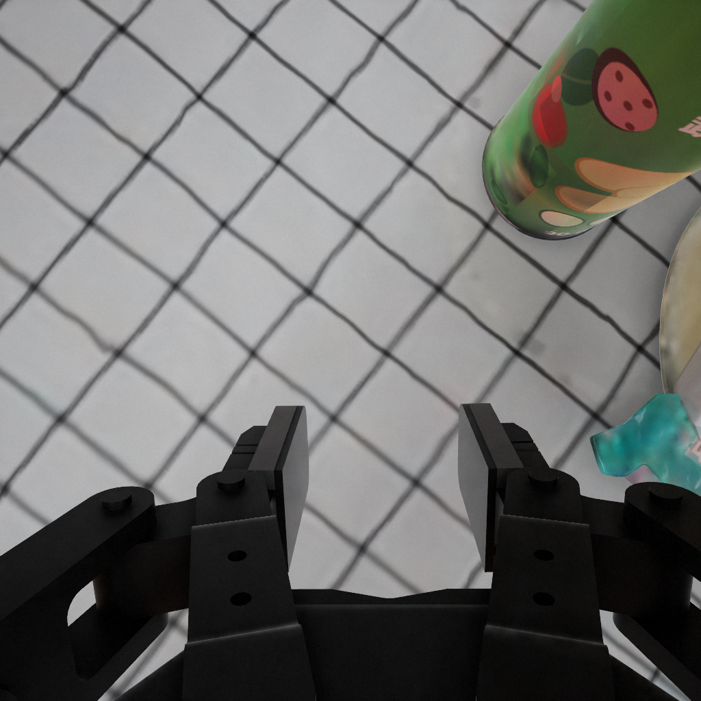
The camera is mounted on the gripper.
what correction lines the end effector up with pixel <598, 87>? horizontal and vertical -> Right: 3 in; up: 3 in
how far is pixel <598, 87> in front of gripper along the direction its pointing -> 3 in
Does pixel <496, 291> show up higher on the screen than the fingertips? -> Yes
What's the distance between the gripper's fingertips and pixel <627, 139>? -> 5 in
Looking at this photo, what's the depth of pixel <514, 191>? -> 11 in
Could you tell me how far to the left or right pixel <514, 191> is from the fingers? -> Right: 2 in
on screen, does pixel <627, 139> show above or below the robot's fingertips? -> Above
